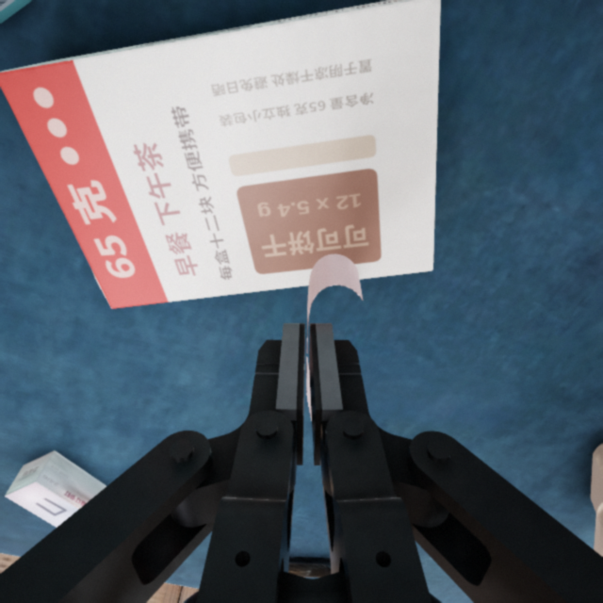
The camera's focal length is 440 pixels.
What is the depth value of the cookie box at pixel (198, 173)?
approx. 0.16 m
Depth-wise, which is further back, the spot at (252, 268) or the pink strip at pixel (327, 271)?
the spot at (252, 268)
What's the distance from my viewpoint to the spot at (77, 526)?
approx. 0.08 m
